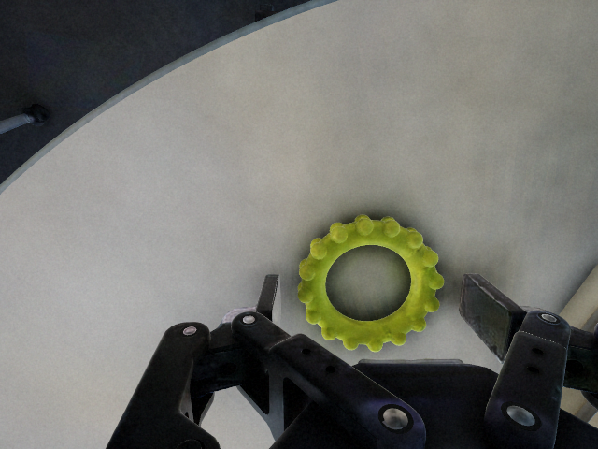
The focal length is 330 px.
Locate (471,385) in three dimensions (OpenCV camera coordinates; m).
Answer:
(0.044, 0.041, 0.083)

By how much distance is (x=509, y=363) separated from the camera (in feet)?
0.27

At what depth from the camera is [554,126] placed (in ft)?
0.47

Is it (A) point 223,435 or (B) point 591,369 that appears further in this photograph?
(A) point 223,435

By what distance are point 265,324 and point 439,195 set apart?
0.323 feet

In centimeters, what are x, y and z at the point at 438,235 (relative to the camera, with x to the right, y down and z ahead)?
(6.7, 0.5, 15.6)

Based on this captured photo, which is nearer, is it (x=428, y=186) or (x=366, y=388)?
(x=366, y=388)

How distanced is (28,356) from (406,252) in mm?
206

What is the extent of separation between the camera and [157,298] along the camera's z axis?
0.17 m

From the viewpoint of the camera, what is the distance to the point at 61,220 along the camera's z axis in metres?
0.16

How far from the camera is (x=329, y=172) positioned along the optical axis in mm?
149

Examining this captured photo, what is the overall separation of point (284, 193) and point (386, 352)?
100mm

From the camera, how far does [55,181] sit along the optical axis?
5.97 inches

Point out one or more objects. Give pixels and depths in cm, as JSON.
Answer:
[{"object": "yellow green ring", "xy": [349, 237], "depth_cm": 14.5}]

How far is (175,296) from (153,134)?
0.262 feet

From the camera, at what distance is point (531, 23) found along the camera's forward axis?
0.13 metres

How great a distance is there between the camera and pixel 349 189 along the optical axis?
151 millimetres

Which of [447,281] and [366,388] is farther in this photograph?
[447,281]
